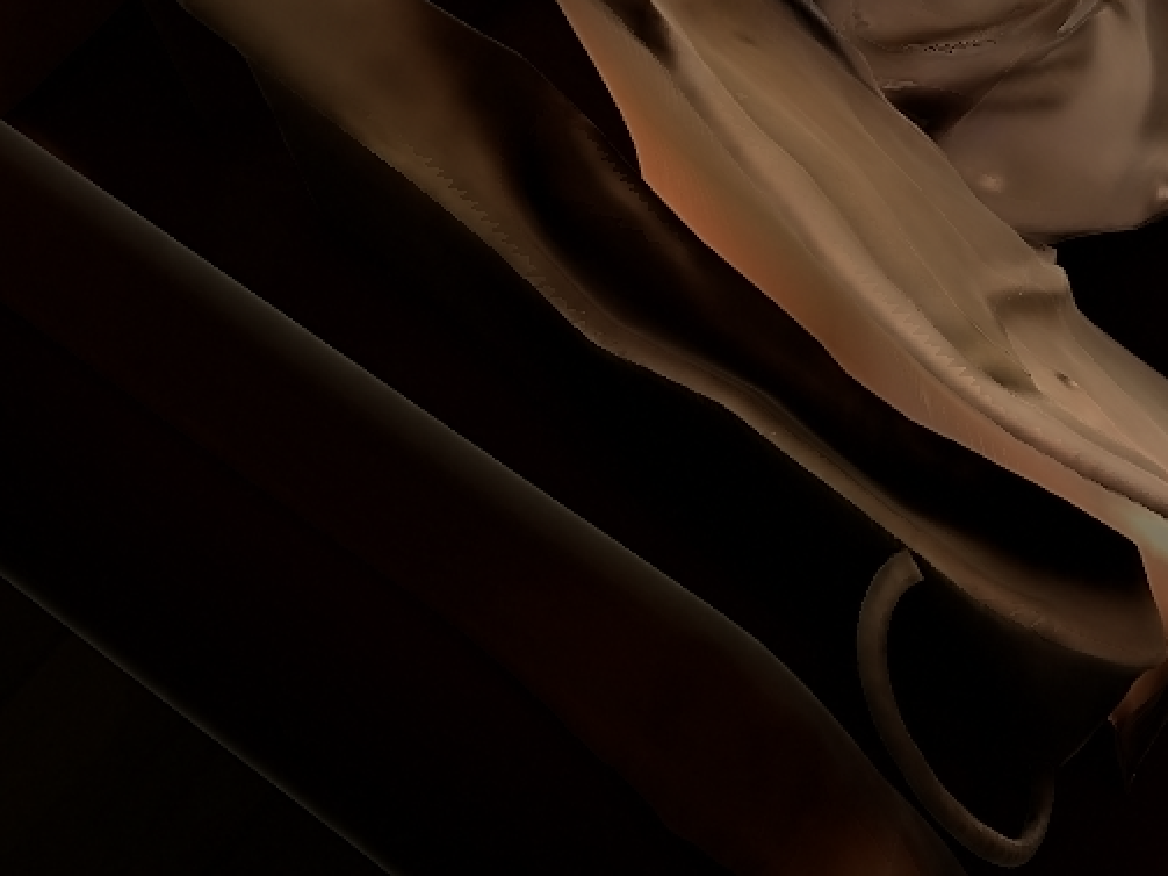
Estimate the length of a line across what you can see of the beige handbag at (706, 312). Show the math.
Real size ≈ 18.5 cm
Edges: (577, 445), (900, 113)
Size in pixels = sqrt((900 - 577)^2 + (445 - 113)^2) = 463 px
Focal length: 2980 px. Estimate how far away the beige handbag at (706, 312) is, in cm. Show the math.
Distance from the camera = focal length * real size / size in pixels = 2980 * 18.5 / 463 = 119.1 cm
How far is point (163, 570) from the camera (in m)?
0.97
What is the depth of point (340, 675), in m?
0.94
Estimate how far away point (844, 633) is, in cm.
112.6
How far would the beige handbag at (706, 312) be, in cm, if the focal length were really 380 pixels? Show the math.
Distance from the camera = focal length * real size / size in pixels = 380 * 18.5 / 463 = 15.2 cm
